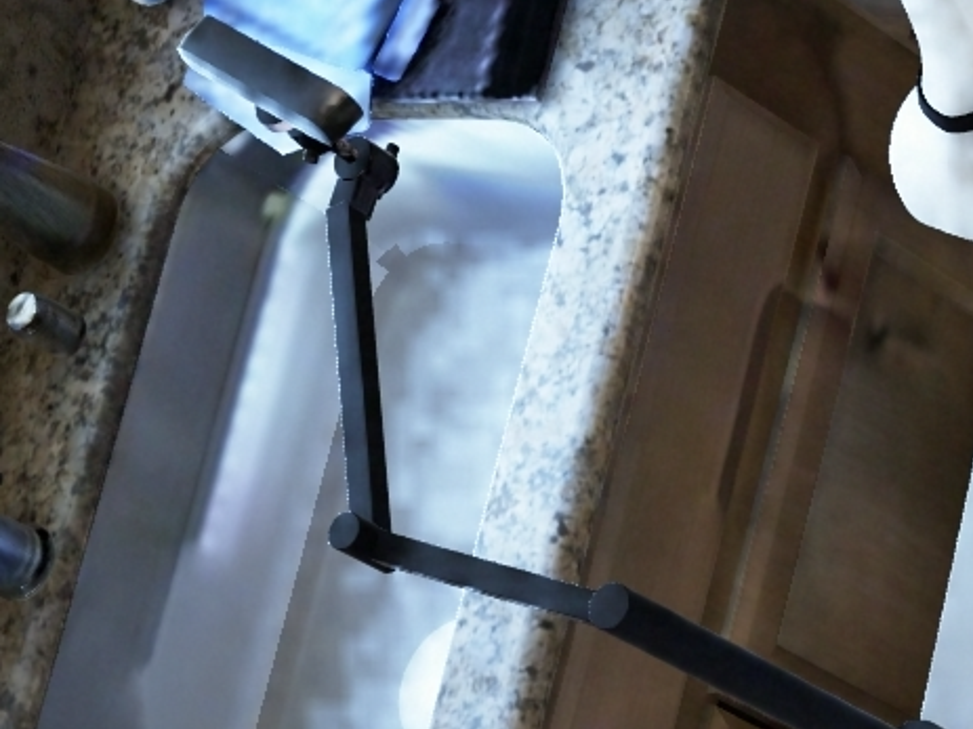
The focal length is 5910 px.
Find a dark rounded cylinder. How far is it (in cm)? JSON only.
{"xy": [53, 215], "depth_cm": 447.7}
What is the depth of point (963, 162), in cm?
347.2
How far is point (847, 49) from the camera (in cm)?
443.5
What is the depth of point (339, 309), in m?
3.877
